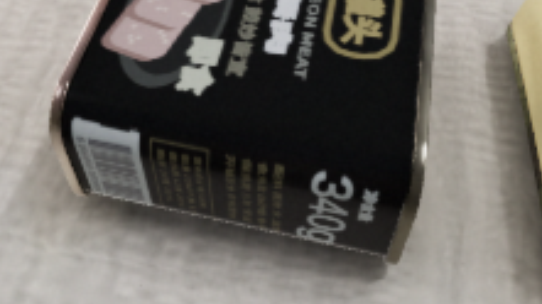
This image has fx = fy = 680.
- How far back from the lens is the surface at x=273, y=20 in cm? Round it.
= 17
- What's the depth to the black container at x=185, y=60 in cm? Round it.
= 17
- What's the range from the camera to the surface at x=339, y=209 in cm? Round it.
= 16
